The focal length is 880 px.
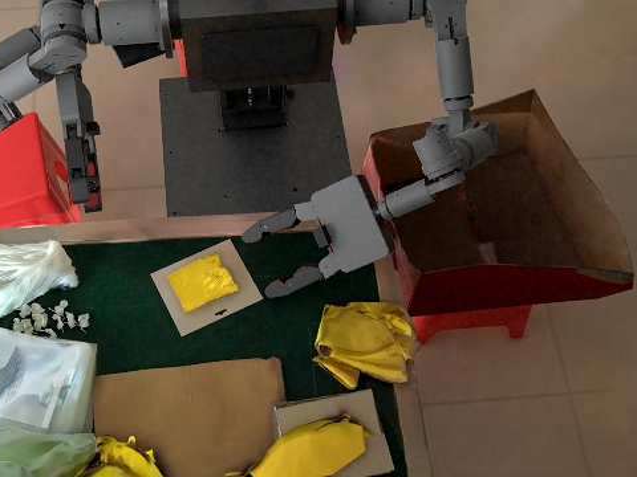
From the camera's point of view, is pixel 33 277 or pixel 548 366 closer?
pixel 33 277

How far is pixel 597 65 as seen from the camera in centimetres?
318.5

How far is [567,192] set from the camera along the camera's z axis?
7.547 feet

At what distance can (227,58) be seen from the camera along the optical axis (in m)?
1.858

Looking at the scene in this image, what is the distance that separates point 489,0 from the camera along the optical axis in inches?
130.11

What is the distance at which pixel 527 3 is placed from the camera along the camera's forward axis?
10.853 feet

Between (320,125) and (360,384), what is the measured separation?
0.923 m

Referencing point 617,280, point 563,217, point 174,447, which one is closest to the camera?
point 174,447

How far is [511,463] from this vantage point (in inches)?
98.27

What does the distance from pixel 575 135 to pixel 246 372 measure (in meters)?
1.713

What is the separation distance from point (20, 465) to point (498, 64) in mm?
2225

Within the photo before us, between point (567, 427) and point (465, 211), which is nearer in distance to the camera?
point (465, 211)

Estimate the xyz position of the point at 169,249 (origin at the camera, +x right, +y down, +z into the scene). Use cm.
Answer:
(-33.3, 2.5, 194.9)

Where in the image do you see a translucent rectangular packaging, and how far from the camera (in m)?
(27,375), 1.753 m

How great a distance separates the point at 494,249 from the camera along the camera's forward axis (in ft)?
7.584

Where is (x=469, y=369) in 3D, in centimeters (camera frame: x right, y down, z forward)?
(44.6, 38.8, 262.0)

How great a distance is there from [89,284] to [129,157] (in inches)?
42.42

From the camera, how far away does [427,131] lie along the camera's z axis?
195.7cm
